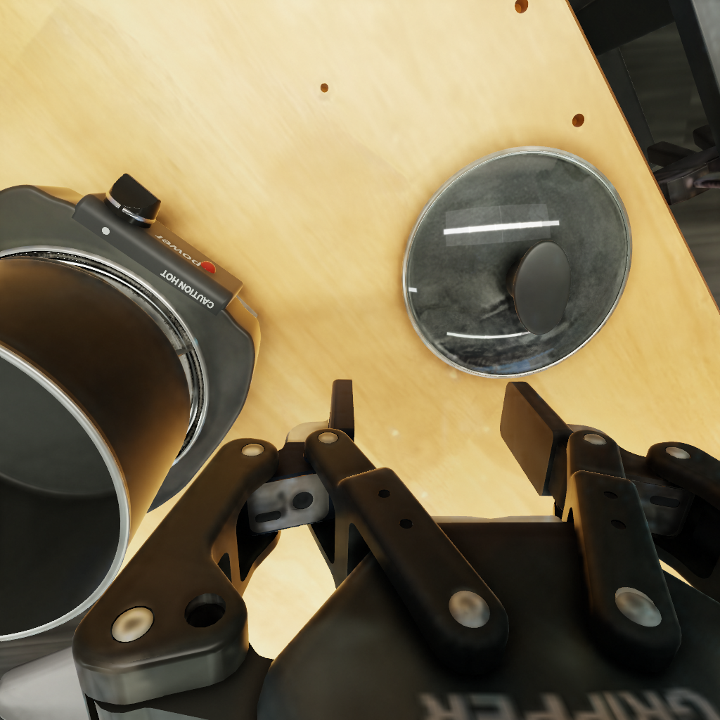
### How much should the end effector move right or left, up or down, and forward or back to get to the glass lid at pixel (x=527, y=223) (millimeters)?
About 94 millimetres right, 44 millimetres up and 166 millimetres forward.

### Distance, please: fingertips to the spot at pixel (x=260, y=598). Answer in millimeters.
The fingertips are 390 millimetres from the spot at pixel (x=260, y=598).

### sideways and vertical correction to aim the gripper at the spot at pixel (x=152, y=494) (millimeters)?
Slide 126 millimetres left and 72 millimetres down.

### Is moving up or moving down in the wrist cam view what aims the gripper at the spot at pixel (x=420, y=89)?
That's a move up.

### How much more forward travel do the fingers need to be level with the spot at pixel (x=152, y=494) (millimeters)?
40 millimetres in the pointing direction.

### How much farther forward along the gripper's axis is the spot at pixel (x=420, y=89) than the fingertips (millimeters)?
Estimated 193 millimetres.

